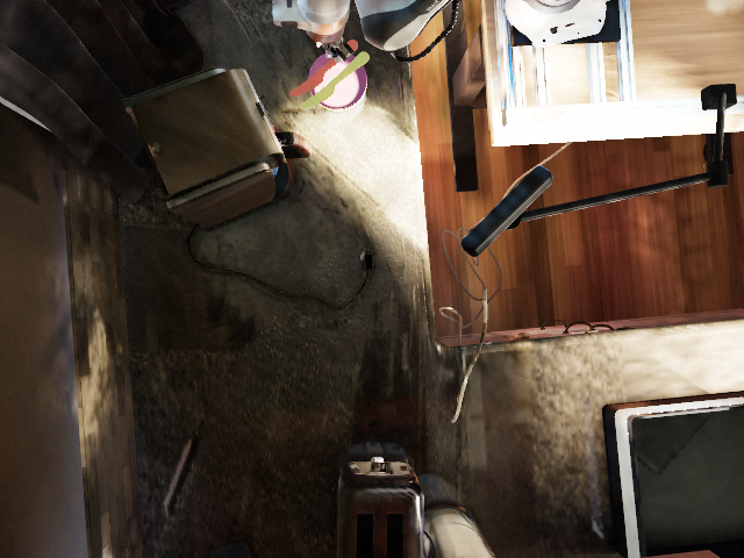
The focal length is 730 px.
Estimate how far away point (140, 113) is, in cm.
115.7
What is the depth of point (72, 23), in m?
1.136
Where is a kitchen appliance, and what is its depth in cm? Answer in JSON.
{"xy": [223, 122], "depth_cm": 117.6}
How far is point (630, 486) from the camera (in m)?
1.431
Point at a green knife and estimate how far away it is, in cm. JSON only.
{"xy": [353, 64], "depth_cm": 147.2}
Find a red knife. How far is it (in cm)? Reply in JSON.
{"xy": [313, 83], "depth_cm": 147.1}
